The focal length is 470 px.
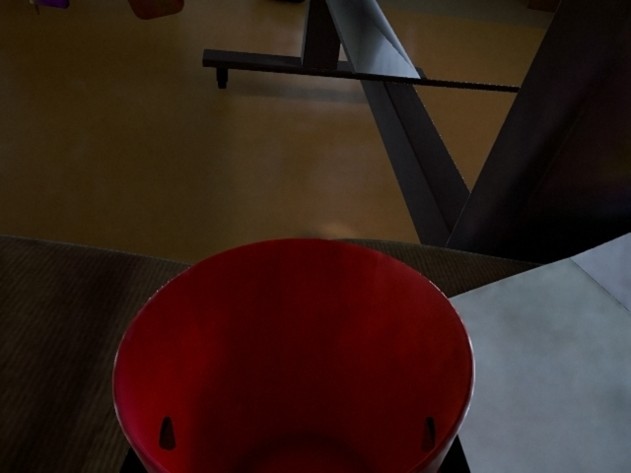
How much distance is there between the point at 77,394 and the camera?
208 mm

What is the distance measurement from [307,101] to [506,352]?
1248mm

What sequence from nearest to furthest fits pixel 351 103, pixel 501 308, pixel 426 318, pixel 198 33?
pixel 426 318 < pixel 501 308 < pixel 351 103 < pixel 198 33

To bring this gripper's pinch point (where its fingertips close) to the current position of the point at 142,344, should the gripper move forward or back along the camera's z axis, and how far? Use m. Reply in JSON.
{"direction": "back", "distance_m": 0.021}

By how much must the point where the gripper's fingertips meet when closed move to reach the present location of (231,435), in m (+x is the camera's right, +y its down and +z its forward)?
(-0.024, 0.015, 0.026)

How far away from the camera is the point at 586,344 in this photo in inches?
9.27

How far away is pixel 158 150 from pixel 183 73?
0.41 m

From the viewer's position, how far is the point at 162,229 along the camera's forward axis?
0.93m

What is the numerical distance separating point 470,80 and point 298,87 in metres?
0.65

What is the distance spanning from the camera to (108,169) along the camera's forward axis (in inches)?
40.79

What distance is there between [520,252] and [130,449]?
28.5cm

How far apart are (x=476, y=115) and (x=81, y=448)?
58.29 inches

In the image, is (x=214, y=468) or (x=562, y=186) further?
(x=562, y=186)

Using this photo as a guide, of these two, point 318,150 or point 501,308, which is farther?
point 318,150

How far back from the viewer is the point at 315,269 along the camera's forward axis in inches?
5.62

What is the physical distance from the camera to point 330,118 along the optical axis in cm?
133.1

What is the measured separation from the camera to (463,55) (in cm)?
182.3

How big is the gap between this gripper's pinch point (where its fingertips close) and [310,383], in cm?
3.2

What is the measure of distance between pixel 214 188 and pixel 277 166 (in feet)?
0.57

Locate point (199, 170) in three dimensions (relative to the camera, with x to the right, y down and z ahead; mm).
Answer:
(-266, -150, 1077)

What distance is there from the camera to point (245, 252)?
0.445ft

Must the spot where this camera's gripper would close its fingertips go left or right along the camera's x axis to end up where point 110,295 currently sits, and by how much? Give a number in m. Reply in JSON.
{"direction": "left", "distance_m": 0.105}

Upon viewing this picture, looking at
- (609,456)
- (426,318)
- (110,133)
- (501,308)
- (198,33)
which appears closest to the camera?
(426,318)

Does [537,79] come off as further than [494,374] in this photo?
Yes

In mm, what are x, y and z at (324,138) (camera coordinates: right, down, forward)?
(25, -261, 1250)

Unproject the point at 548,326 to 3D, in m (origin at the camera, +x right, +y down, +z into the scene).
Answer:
(0.120, 0.046, 0.241)

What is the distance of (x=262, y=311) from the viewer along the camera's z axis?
14.8cm
